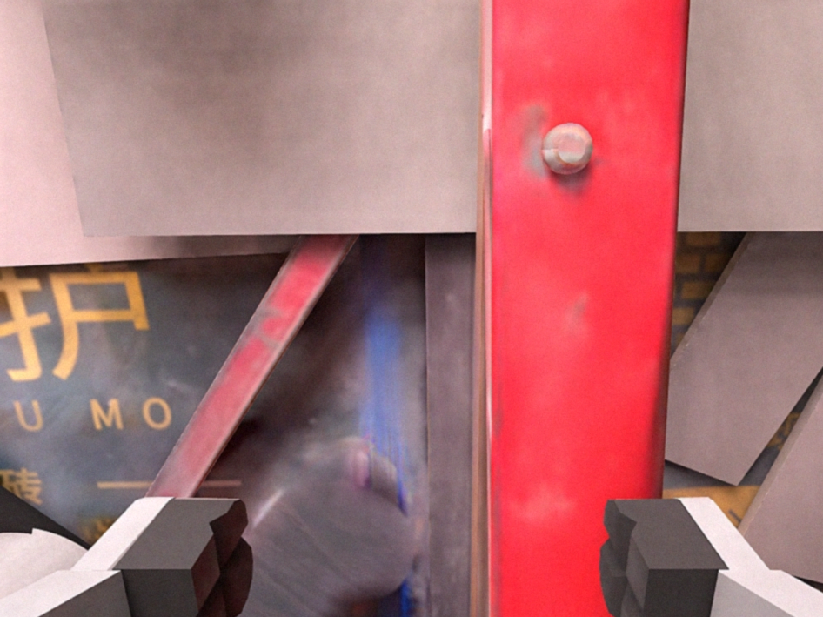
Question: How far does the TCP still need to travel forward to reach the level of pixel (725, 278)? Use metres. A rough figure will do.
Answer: Roughly 0.29 m

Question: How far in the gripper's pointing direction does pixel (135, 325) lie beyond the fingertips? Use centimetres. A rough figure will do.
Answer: Roughly 30 cm

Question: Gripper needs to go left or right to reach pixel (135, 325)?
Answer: Left

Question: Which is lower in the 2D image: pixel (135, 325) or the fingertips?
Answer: The fingertips

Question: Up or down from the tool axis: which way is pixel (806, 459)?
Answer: Down

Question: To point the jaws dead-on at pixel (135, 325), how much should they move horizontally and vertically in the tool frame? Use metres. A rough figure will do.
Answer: Left: 0.22 m, down: 0.06 m

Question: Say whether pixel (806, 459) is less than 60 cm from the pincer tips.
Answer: Yes

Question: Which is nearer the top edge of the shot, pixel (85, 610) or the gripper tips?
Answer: The gripper tips

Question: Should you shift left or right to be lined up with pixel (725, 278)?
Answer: Right

